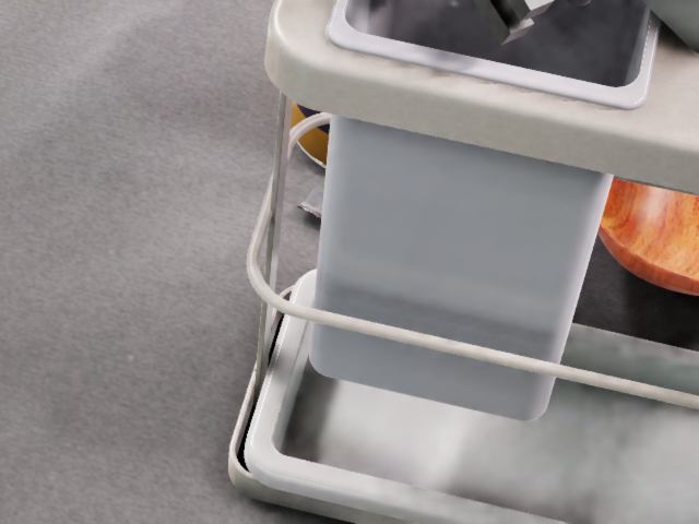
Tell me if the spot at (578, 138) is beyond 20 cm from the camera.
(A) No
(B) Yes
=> B
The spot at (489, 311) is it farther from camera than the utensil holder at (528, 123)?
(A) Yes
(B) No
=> A
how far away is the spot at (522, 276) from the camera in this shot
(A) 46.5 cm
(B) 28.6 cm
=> A
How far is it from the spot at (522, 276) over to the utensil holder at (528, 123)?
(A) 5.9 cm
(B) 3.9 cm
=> A
